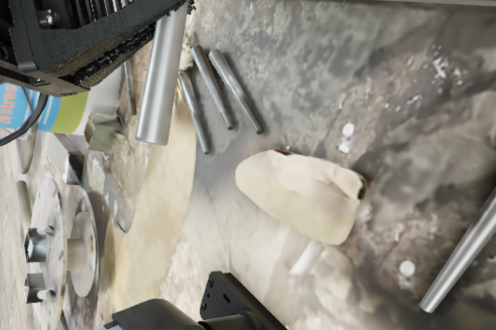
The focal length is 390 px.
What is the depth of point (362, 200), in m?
0.332
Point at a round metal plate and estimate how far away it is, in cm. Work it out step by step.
Pixel: (39, 282)
Opposite edges: (25, 256), (97, 257)
Size in the image = √((97 - 25)² + (257 - 256)²) = 72 px
Physical size ≈ 16.5 cm
Distance from the camera = focal length × physical size / size in the image = 390 × 16.5 / 72 = 89.4 cm
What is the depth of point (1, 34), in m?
0.188
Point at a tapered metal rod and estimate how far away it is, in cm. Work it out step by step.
Pixel: (166, 53)
Opposite edges: (153, 37), (183, 41)
Size in the image = √((183 - 153)² + (41 - 37)²) = 30 px
Physical size ≈ 1.5 cm
Distance from the camera = focal length × physical size / size in the image = 390 × 1.5 / 30 = 19.5 cm
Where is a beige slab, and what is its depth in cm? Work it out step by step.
Pixel: (280, 175)
Opposite edges: (284, 223), (310, 156)
Size in the image = √((310 - 284)² + (223 - 156)²) = 72 px
Physical size ≈ 7.3 cm
Distance from the camera = focal length × physical size / size in the image = 390 × 7.3 / 72 = 39.5 cm
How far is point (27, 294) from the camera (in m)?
0.910
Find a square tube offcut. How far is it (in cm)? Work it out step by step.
Pixel: (104, 127)
Opposite edges: (100, 151), (107, 114)
Size in the image = √((107 - 100)² + (151 - 114)²) = 38 px
Physical size ≈ 7.9 cm
Distance from the camera = focal length × physical size / size in the image = 390 × 7.9 / 38 = 81.1 cm
